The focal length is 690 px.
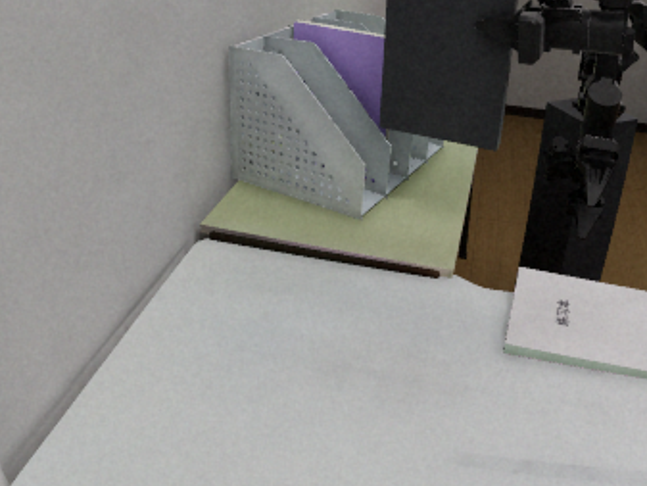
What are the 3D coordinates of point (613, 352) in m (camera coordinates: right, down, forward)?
(0.362, 0.142, 0.810)

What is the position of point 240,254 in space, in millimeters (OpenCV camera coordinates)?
(-122, 17, 1018)

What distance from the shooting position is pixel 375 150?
3.642 feet

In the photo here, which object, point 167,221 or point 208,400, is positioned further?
point 167,221

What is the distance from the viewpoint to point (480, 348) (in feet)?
2.770

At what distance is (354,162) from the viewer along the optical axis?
1037 mm

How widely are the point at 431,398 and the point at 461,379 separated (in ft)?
0.168

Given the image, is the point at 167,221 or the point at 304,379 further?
the point at 167,221

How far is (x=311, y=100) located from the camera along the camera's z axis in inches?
40.44

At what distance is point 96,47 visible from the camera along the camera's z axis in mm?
713

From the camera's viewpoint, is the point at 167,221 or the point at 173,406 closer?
the point at 173,406

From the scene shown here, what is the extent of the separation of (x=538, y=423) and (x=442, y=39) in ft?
1.730

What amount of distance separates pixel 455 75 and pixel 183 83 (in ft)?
1.263

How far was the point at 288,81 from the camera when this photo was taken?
40.66 inches

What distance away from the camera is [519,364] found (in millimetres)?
818

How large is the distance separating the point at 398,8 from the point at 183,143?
1.191ft

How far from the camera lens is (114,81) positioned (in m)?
0.764
